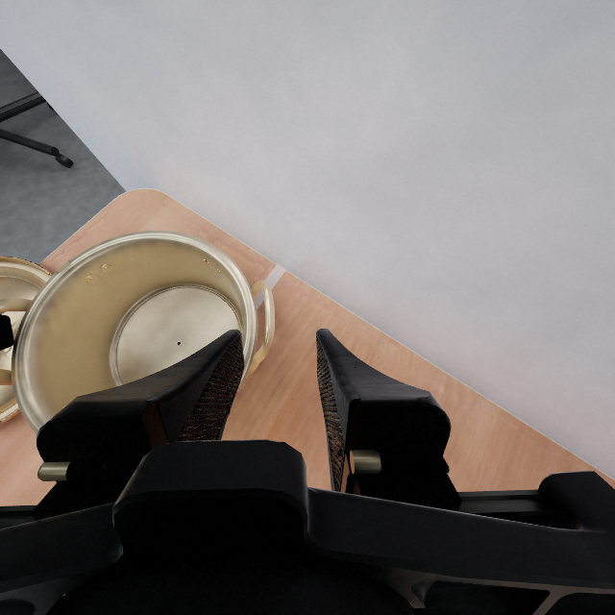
1. More than 3.8 in between the camera and the point at <42, 470>?
Options: Yes | No
No
2. Find which of the point at <220, 367> and the point at <241, 286> lies farther from the camera.
Options: the point at <241, 286> | the point at <220, 367>
the point at <241, 286>
3. Give me the direct distance from the point at <220, 367> to the point at <42, 470>. Round it.
2 in.
